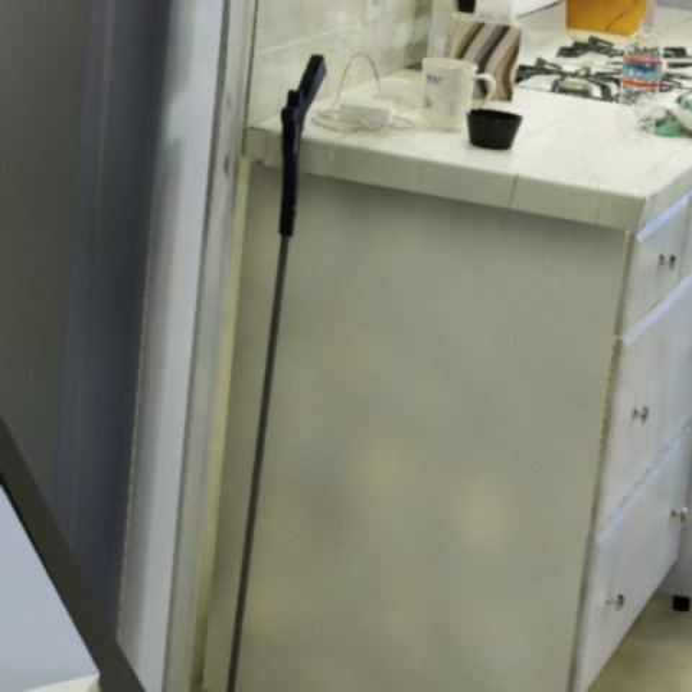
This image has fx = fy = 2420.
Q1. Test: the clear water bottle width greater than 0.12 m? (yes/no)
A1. No

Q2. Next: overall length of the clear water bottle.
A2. I make the clear water bottle about 0.2 m.

